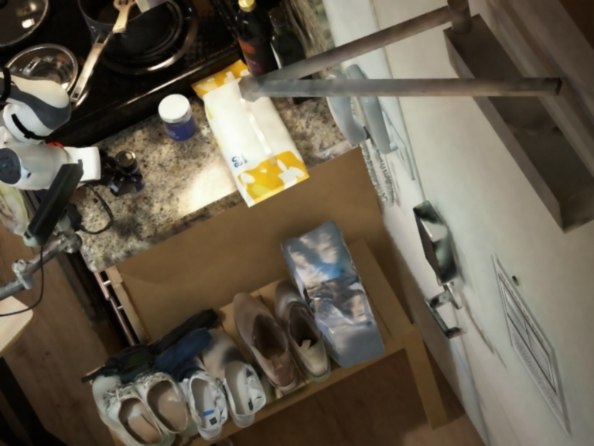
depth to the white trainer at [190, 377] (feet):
15.4
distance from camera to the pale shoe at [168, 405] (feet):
15.5
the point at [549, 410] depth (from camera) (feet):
12.7
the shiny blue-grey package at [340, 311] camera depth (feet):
15.1
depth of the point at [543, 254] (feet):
10.5
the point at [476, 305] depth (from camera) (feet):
13.5
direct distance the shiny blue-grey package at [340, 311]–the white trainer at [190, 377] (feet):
1.2
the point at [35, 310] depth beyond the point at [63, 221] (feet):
4.4
